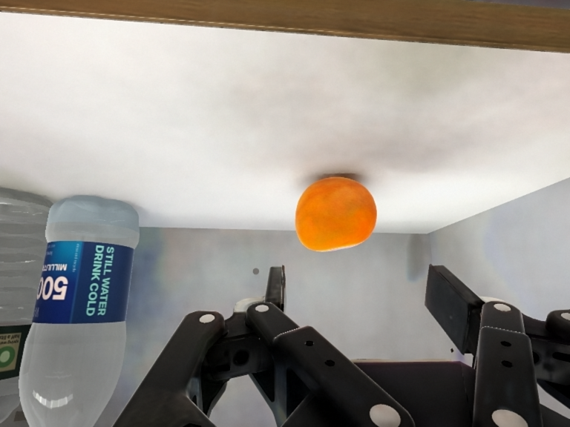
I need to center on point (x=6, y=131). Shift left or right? left
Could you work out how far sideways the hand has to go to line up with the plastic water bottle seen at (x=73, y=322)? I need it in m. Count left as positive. 0.192
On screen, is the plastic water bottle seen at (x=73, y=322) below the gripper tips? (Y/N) Y
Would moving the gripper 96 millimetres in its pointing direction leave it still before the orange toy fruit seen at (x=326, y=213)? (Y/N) N
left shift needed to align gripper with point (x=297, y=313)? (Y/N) Y
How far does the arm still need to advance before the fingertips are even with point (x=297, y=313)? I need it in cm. 19.2
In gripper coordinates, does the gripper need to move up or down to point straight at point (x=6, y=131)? up
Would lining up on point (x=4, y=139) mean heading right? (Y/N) N
